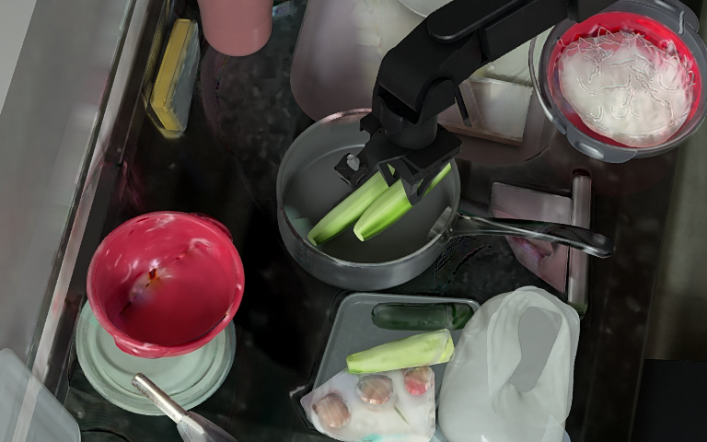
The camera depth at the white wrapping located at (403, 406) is 1.9 m.
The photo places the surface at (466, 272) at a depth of 2.0 m.
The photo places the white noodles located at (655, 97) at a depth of 2.1 m.
